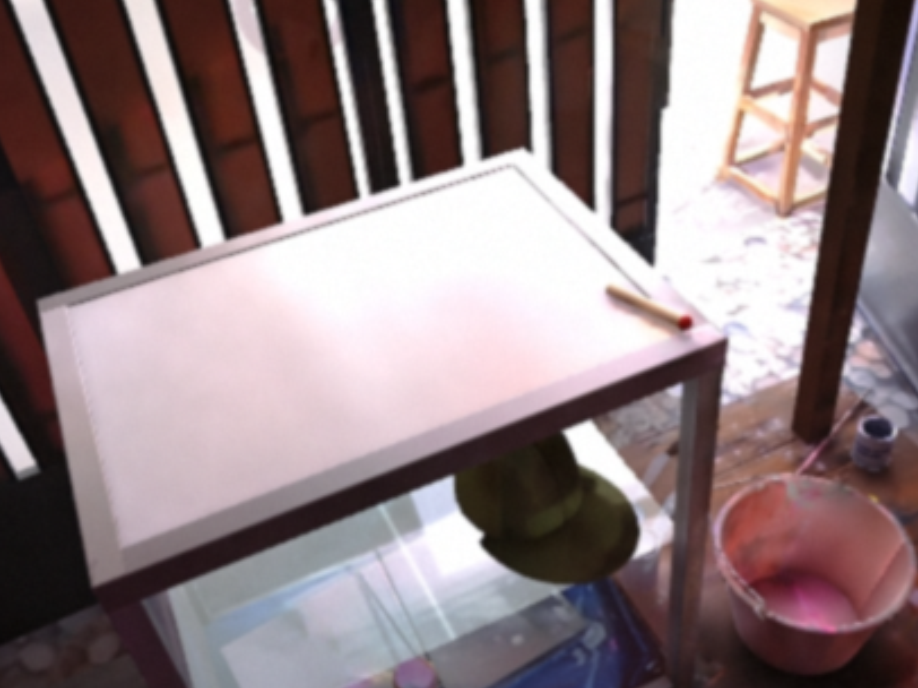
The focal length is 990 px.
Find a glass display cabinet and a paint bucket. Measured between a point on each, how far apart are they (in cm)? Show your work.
Glass display cabinet: pixel (274, 471), depth ≈ 80.7 cm
Paint bucket: pixel (783, 562), depth ≈ 138.6 cm
Gap across the image ≈ 62.2 cm
Depth gap = 138.6 - 80.7 = 57.9 cm
Distance = sqrt(gap across the image^2 + depth gap^2) = sqrt(62.2^2 + 57.9^2) = 85.0 cm
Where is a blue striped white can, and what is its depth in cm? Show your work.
Pixel: (871, 456)
Opposite edges: (865, 467), (881, 416)
Span in the image = sqrt((881 - 865)^2 + (467 - 416)^2) = 53 px
Actual span ≈ 8.2 cm
Depth = focal length * actual span / span in the image = 990 * 8.2 / 53 = 153.2 cm
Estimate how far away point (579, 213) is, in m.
1.047
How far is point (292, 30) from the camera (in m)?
1.733
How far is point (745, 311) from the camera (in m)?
2.956
